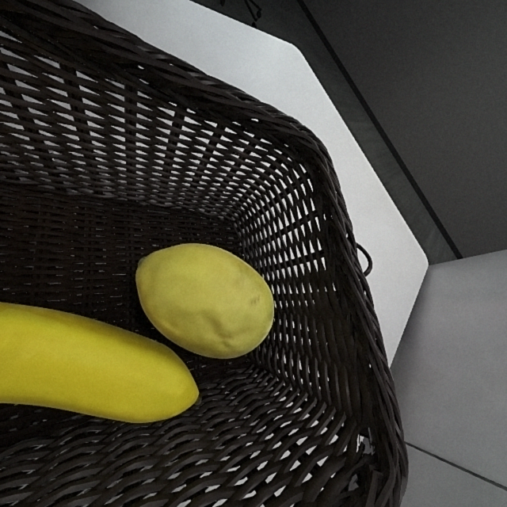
### The pale yellow oval fruit at <173, 289> — how long is it?
7.6 centimeters

### Give me the width of the pale yellow oval fruit at <173, 289>, please.
5.3 centimeters

### dist the black basket at <112, 51> to the yellow banana at <36, 339>?
11.4 centimeters

